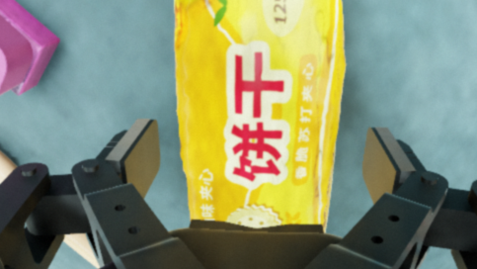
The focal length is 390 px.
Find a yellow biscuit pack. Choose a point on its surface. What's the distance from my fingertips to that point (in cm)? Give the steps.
Where the fingertips would meet: pixel (261, 142), depth: about 15.3 cm
Yellow biscuit pack: pixel (278, 105), depth: about 12.5 cm
Ahead = object depth - fingertip depth = 12.5 - 15.3 = -2.8 cm
Right of the fingertips: about 0.5 cm
Down from the fingertips: about -1.6 cm
Total distance = sqrt(ahead^2 + right^2 + down^2) = sqrt((-2.8)^2 + 0.5^2 + (-1.6)^2) = 3.3 cm
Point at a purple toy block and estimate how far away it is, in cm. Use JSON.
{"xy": [17, 58], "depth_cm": 14.6}
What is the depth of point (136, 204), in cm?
8.1
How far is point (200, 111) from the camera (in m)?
0.126
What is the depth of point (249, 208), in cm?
13.7
